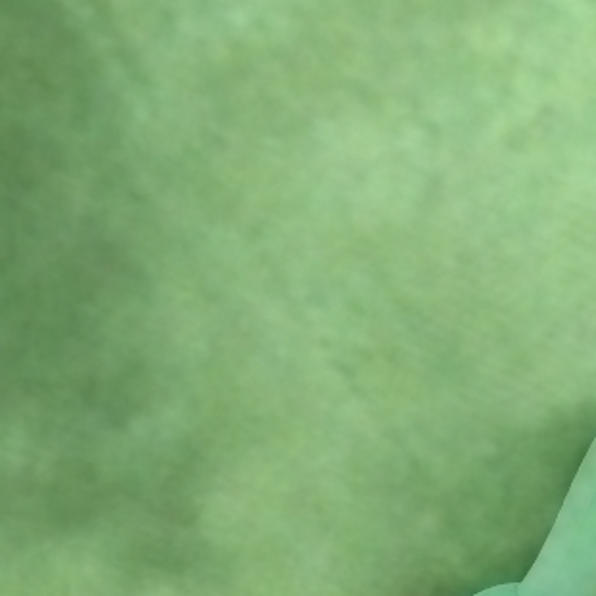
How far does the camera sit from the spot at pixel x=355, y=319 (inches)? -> 5.8 in
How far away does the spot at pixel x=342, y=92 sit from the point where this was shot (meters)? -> 0.133 m
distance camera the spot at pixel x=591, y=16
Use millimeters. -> 121 mm
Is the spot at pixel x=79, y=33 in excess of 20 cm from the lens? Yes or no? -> no
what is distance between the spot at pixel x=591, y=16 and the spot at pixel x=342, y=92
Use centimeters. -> 3.9 cm
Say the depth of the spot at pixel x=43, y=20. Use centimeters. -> 13.7 cm
